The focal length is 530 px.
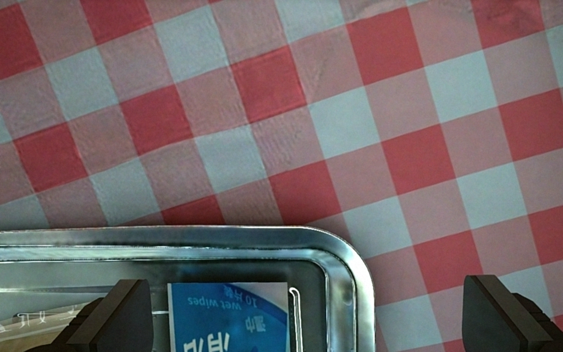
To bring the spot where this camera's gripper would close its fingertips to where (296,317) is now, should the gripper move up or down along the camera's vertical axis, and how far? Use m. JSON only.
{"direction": "down", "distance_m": 0.042}

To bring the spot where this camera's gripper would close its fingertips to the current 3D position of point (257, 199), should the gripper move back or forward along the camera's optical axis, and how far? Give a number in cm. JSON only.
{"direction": "forward", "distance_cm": 12.7}

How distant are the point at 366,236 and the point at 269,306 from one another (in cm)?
6.3

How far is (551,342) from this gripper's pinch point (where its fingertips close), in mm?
67

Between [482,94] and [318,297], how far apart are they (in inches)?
5.31

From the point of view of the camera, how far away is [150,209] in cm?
28.2

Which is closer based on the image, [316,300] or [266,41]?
[266,41]

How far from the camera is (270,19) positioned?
260 mm

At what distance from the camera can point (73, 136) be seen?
0.905 ft

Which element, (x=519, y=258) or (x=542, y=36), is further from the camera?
(x=519, y=258)

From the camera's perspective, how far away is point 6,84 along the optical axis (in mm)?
272

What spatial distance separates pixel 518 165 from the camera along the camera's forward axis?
0.885ft

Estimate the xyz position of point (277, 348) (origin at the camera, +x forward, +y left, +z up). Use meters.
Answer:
(0.278, 0.002, -0.091)

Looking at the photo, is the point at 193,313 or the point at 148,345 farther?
the point at 193,313

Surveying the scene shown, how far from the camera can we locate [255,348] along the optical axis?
275 millimetres

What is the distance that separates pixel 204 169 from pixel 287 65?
0.07m

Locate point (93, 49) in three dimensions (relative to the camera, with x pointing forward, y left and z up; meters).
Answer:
(0.266, 0.095, 0.064)

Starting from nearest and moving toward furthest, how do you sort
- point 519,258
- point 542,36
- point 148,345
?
point 148,345 → point 542,36 → point 519,258

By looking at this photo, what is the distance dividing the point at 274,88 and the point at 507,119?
0.12 m

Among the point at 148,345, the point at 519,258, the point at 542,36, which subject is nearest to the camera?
the point at 148,345

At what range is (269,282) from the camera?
0.28 m

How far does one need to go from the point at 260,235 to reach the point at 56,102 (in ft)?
0.41

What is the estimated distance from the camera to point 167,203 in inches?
11.08

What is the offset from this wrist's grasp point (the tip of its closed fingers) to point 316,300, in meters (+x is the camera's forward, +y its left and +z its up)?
(0.135, -0.012, -0.032)

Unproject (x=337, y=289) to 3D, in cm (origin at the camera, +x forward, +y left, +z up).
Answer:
(27.8, -3.0, -5.9)

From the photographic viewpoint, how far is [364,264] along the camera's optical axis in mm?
266
